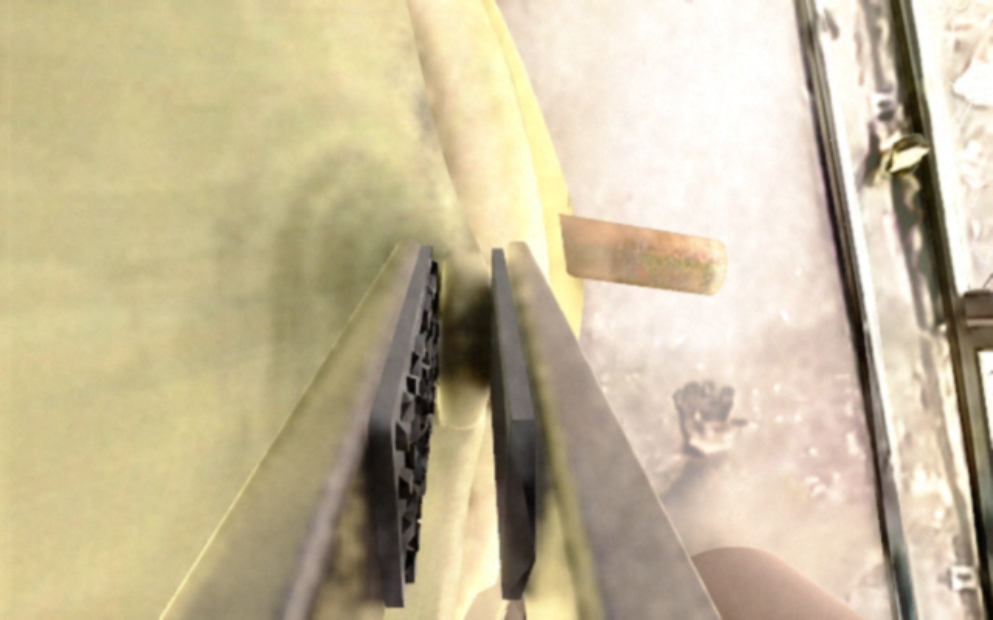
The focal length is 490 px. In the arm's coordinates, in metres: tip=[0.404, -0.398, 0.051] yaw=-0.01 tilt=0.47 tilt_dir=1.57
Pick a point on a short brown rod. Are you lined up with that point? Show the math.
Short brown rod: pixel (703, 258)
Going straight down, the gripper lands at: (466, 316)
Gap right in the picture ≈ 0.091 m
Gap up in the picture ≈ 0.024 m
Picture right, in the arm's axes = (cos(yaw), sin(yaw)) = (cos(-0.01), sin(-0.01)) = (1.000, -0.010)
Picture up, in the arm's axes = (-sin(yaw), cos(yaw)) = (0.010, 1.000)
Move = gap right × picture right + gap up × picture up = 0.091 × (1.000, -0.010) + 0.024 × (0.010, 1.000) = (0.091, 0.023) m
Goal = tip + move = (0.404, -0.398) + (0.091, 0.023) = (0.495, -0.375) m
Length of the move = √(0.091² + 0.023²) = 0.094 m
Lined up (within 0.02 m)? 0.094 ≥ 0.02, so no
